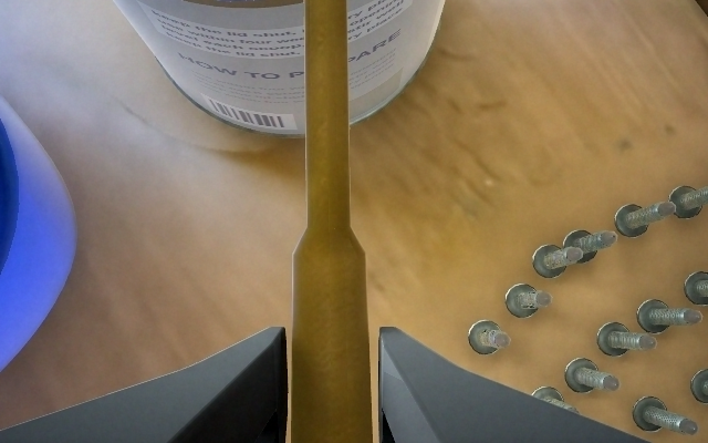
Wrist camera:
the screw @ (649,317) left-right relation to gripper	right
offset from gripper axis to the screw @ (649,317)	12.1 cm right and 7.7 cm down
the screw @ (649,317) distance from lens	29.0 cm
